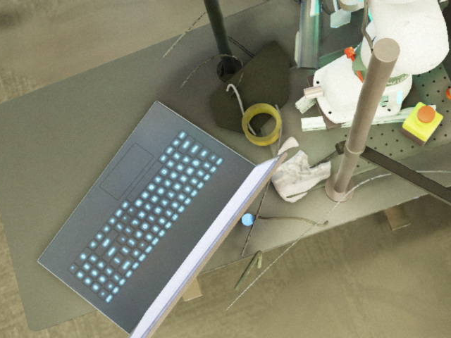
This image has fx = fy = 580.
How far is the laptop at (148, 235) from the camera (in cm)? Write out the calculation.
Real size ≈ 48.3 cm
Endpoints: (95, 307), (219, 141)
Size in pixels = √((219 - 95)² + (307 - 141)²) = 207 px
Distance = focal length × real size / size in pixels = 580 × 48.3 / 207 = 135.3 cm
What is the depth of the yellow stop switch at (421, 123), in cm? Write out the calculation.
Real size ≈ 6.3 cm
Endpoints: (409, 114), (432, 132)
Size in pixels = √((432 - 409)² + (132 - 114)²) = 29 px
Distance = focal length × real size / size in pixels = 580 × 6.3 / 29 = 126.0 cm
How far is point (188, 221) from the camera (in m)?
1.345
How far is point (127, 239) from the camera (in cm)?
135.7
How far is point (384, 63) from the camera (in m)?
0.628
